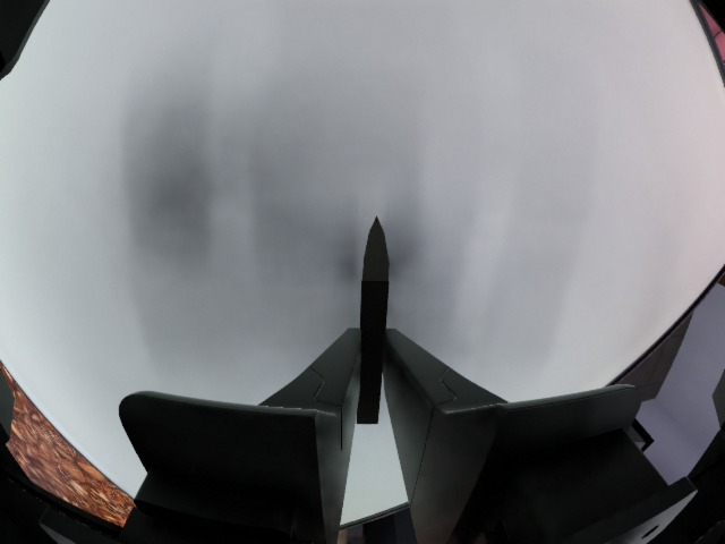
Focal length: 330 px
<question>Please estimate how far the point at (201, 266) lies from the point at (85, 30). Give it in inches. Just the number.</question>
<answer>5.5</answer>
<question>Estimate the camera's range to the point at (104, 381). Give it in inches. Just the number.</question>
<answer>5.9</answer>
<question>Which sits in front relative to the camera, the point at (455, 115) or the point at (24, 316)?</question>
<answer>point at (455, 115)</answer>
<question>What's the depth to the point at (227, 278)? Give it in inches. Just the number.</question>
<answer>5.2</answer>
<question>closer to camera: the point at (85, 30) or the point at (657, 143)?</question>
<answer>point at (85, 30)</answer>
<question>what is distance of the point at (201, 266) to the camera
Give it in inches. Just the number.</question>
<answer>5.1</answer>
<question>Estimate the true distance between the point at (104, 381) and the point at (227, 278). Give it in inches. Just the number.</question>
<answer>4.7</answer>
